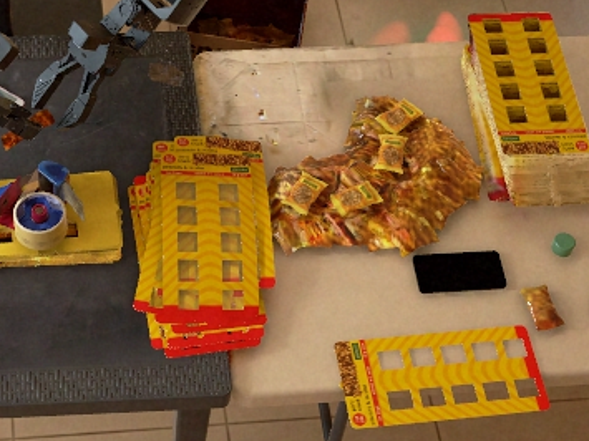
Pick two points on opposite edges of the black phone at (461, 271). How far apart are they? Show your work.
Real size ~ 15.6 cm
Opposite edges: (415, 274), (502, 269)
Size in the image = sqrt((502 - 415)**2 + (274 - 269)**2) = 87 px
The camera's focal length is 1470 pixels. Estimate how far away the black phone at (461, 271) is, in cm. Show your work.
Depth = focal length * real size / size in the image = 1470 * 15.6 / 87 = 263.6 cm
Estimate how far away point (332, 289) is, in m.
2.531
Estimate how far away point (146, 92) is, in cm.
275.3
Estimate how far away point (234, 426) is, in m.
3.178
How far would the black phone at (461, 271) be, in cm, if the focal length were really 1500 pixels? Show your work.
Depth = focal length * real size / size in the image = 1500 * 15.6 / 87 = 269.0 cm
